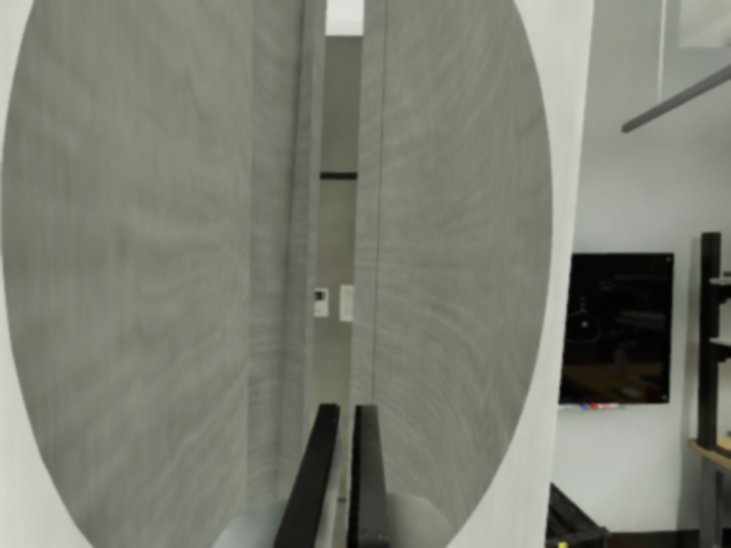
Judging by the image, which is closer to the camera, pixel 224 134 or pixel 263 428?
pixel 224 134

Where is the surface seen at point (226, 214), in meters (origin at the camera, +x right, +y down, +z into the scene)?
(-0.041, -0.018, 0.064)

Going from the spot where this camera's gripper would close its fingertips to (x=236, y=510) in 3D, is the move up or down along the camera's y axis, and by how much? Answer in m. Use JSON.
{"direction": "down", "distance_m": 0.032}

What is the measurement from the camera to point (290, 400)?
15.3cm

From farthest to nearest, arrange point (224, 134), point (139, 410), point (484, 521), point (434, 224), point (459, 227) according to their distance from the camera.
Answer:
point (434, 224), point (459, 227), point (224, 134), point (139, 410), point (484, 521)

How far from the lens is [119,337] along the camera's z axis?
0.108 feet

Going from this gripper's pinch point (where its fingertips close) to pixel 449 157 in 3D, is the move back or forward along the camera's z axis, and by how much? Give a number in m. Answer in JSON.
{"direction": "forward", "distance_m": 0.025}

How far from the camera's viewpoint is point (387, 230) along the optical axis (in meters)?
0.139

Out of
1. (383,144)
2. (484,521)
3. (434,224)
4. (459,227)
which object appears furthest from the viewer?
(383,144)

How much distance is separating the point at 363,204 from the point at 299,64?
10.8 cm

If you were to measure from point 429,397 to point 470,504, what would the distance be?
4.6 centimetres

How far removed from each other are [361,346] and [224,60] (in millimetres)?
153

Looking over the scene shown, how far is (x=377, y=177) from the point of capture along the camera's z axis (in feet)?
0.476

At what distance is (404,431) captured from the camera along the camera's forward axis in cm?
12.9

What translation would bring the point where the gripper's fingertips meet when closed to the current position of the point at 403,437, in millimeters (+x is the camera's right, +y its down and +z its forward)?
(28, 47, 60)

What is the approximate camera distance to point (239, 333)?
0.245 feet

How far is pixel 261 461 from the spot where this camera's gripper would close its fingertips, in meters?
0.134

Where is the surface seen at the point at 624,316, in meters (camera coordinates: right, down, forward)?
(1.510, 0.245, 1.251)

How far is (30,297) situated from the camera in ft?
0.066

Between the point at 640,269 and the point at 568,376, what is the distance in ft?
2.451

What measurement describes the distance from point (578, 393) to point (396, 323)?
5.869 ft

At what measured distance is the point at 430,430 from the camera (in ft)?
0.357

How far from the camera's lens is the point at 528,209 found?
0.124 feet

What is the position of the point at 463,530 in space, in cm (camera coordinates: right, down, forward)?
(0.5, 1.3, 1.1)

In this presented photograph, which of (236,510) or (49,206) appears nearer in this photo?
(49,206)

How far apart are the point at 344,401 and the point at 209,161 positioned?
6.170ft

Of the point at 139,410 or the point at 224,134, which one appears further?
the point at 224,134
